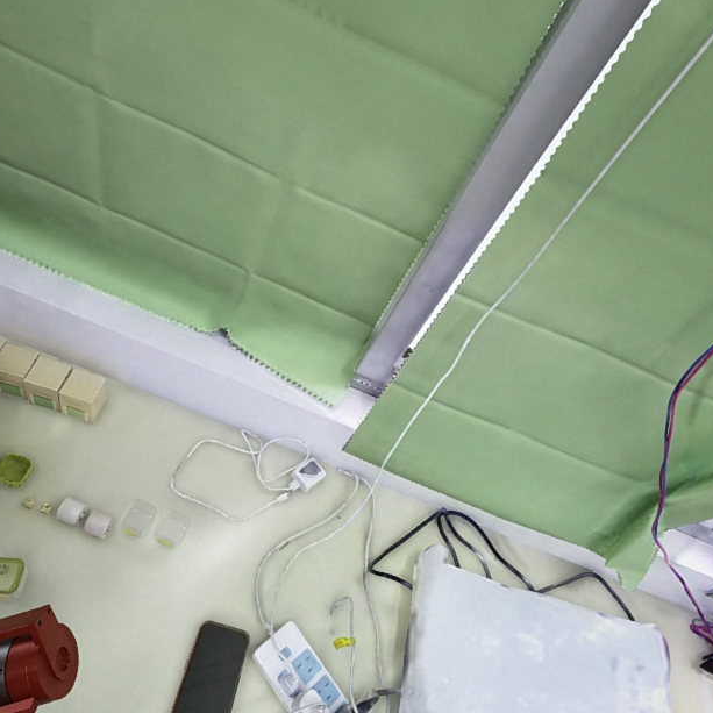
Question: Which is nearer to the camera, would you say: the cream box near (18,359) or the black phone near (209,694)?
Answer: the black phone

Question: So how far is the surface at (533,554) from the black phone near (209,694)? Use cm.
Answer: roughly 61.3 centimeters

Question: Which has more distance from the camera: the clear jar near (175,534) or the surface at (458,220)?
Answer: the clear jar near (175,534)

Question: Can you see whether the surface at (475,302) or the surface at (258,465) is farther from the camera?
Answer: the surface at (258,465)

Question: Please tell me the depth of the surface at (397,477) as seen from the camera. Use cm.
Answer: roughly 95.2 centimeters

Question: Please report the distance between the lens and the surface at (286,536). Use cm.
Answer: roughly 87.3 centimeters

